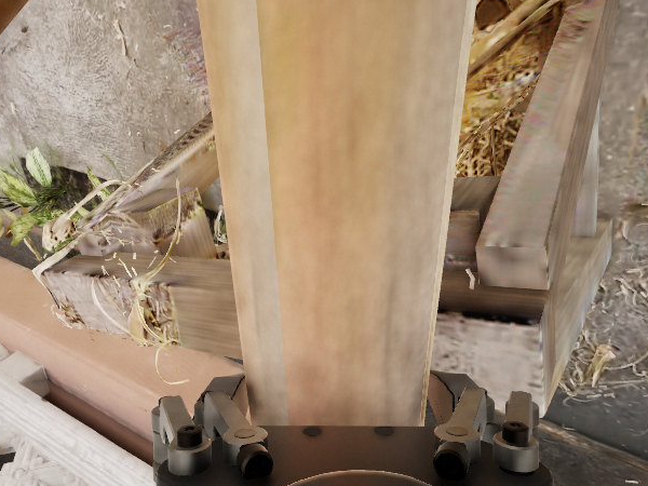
Checking: how far is the spot at column 367, row 351 from my camera right now? [cm]
Answer: Looks like 15.4 cm.
Could you check if the spot at column 355, row 262 is closer to the camera than 9 cm? Return a boolean.
Answer: False
Find the distance between the speckled plant at column 9, row 181 and the camera. [cm]
Answer: Roughly 106.3 cm from the viewpoint.
the depth at the spot at column 306, row 79? [cm]
Answer: Around 11.6 cm.
I'd like the distance from the camera to the spot at column 348, row 294. [cm]
Answer: The depth is 14.3 cm.
Work out how far the speckled plant at column 9, row 181 is from the spot at column 422, row 189. [cm]
Answer: I'd say 118.0 cm.
Which of the spot at column 422, row 189 and the spot at column 474, row 370 is the camera farther from?
Answer: It would be the spot at column 474, row 370.
